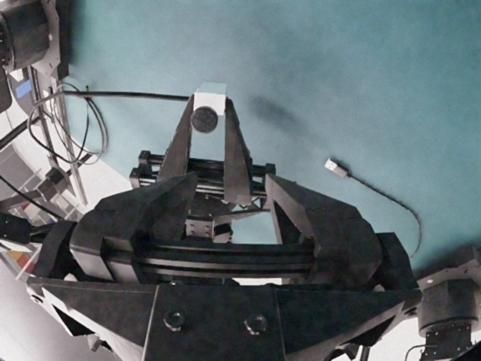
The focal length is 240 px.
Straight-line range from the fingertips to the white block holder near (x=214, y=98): 3 in.
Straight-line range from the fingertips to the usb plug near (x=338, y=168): 7 in.
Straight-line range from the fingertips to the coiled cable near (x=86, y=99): 16 in.
